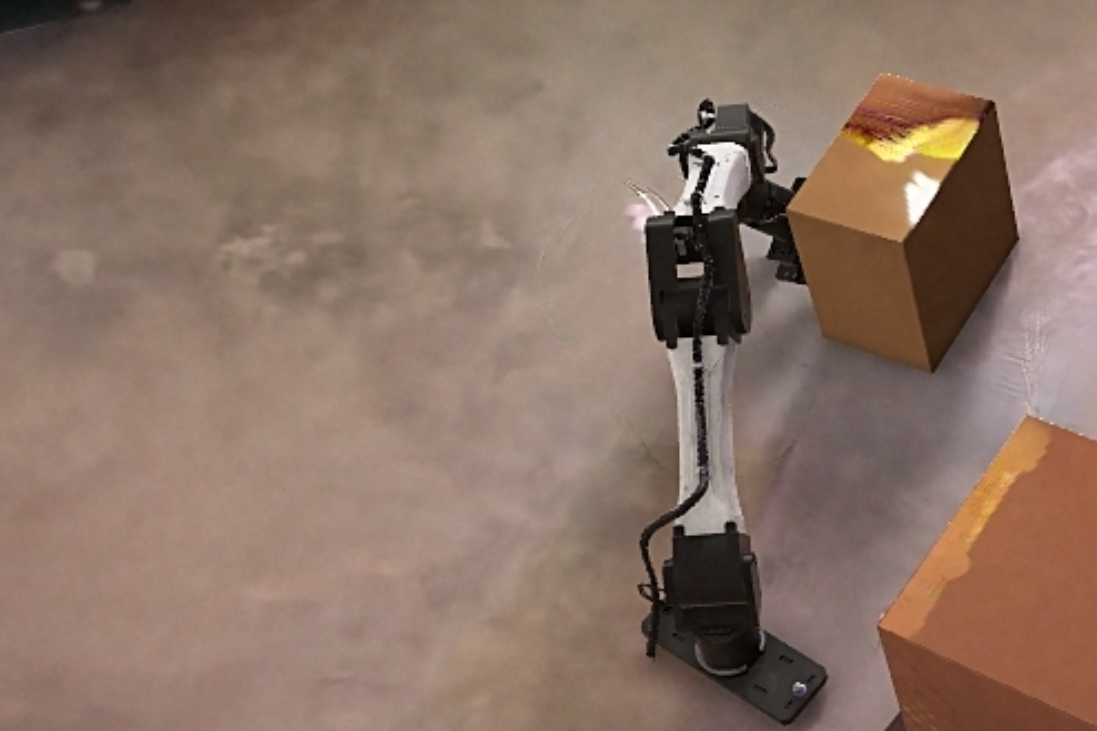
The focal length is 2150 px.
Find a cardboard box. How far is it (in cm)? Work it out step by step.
Position in the image: (900, 207)
Opposite edges: (828, 339), (983, 97)
Span in pixels = sqrt((983 - 828)**2 + (339 - 97)**2) = 287 px
Physical span ~ 32.9 cm
Depth = focal length * physical span / span in pixels = 2150 * 32.9 / 287 = 246.5 cm
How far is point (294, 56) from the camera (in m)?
2.968
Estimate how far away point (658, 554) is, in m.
2.276
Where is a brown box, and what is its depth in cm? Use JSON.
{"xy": [1035, 649], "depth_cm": 185.9}
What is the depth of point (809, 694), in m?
2.105
